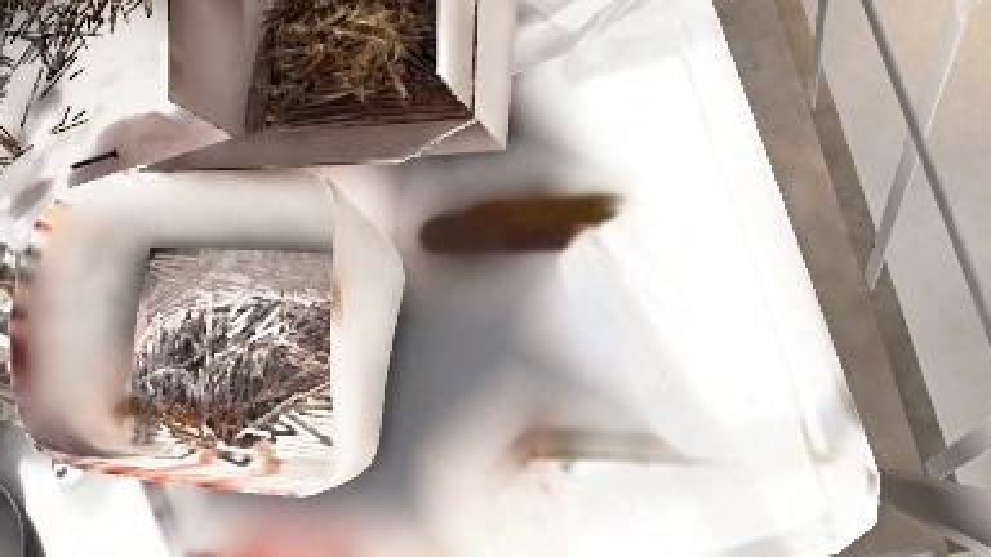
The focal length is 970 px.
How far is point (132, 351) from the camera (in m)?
0.523
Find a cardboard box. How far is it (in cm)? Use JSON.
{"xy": [210, 68], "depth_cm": 44.1}
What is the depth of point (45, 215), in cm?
46.5
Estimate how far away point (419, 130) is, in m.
0.405
